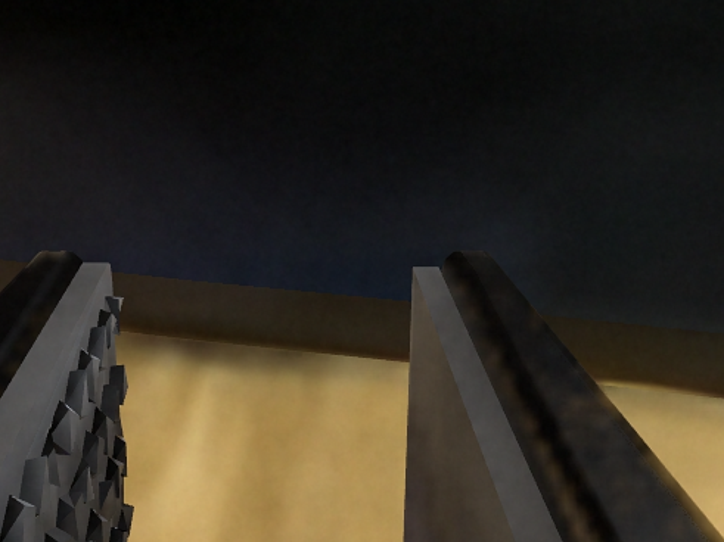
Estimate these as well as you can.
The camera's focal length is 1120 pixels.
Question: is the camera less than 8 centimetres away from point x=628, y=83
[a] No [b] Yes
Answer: a

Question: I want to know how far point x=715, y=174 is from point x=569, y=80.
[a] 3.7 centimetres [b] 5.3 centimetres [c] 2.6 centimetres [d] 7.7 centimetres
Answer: c

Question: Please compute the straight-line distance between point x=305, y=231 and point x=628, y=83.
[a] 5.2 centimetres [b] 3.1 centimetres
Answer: a

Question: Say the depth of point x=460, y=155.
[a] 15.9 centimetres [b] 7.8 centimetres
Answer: a

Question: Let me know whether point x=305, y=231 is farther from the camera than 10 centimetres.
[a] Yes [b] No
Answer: a

